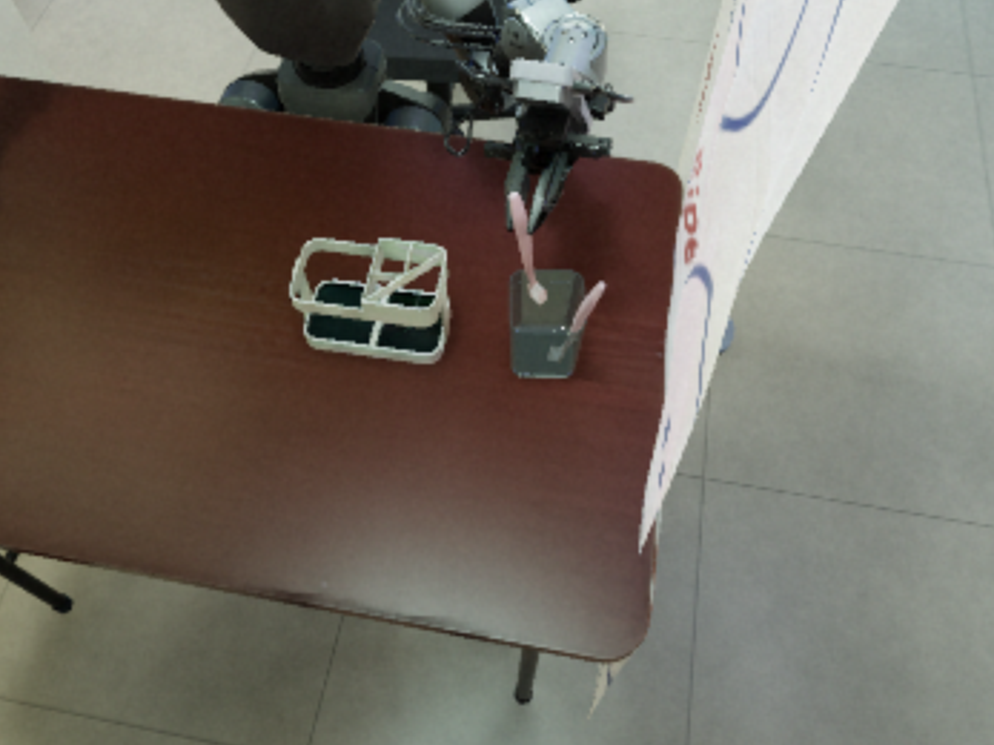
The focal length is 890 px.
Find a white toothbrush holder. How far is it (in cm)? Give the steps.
Pixel: (391, 319)
Edges: (289, 286), (449, 306)
Size in pixels = √((449 - 289)² + (306 - 286)²) = 161 px
Real size ≈ 16.4 cm
Distance from the camera = focal length × real size / size in pixels = 890 × 16.4 / 161 = 90.7 cm
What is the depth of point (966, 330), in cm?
183.5
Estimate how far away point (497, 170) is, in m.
1.097
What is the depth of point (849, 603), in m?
1.550
